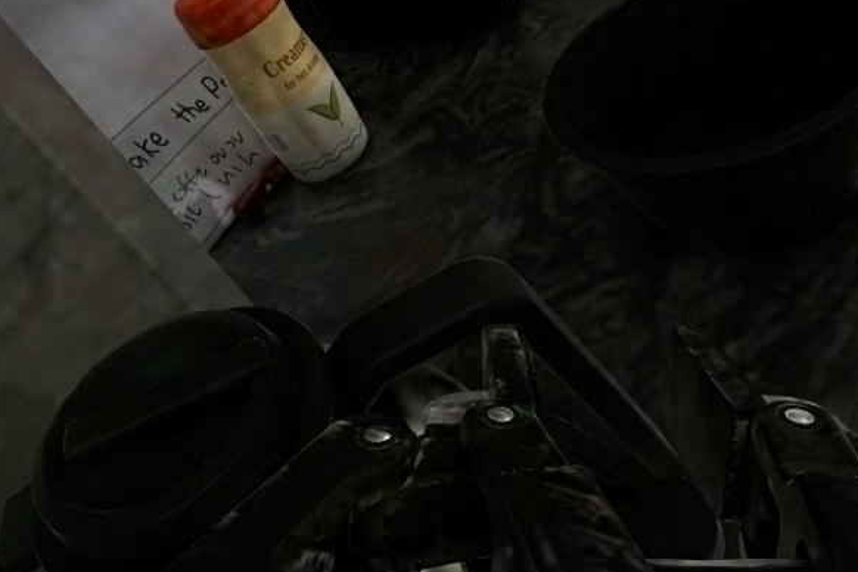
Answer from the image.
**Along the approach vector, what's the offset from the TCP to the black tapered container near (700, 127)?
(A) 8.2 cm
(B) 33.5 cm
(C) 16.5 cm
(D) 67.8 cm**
(B)

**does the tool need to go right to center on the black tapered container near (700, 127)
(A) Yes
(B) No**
(A)

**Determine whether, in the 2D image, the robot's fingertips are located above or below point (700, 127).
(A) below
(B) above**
(A)

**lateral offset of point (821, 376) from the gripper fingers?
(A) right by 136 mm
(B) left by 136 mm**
(A)

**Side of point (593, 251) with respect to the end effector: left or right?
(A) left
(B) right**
(B)

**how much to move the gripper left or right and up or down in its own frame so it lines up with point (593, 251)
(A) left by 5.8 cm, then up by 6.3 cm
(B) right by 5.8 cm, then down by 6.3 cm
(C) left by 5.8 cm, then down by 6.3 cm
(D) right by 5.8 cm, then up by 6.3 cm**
(B)

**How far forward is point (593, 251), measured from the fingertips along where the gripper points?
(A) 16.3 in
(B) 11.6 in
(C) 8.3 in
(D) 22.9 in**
(B)

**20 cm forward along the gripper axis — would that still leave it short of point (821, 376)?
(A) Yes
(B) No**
(B)

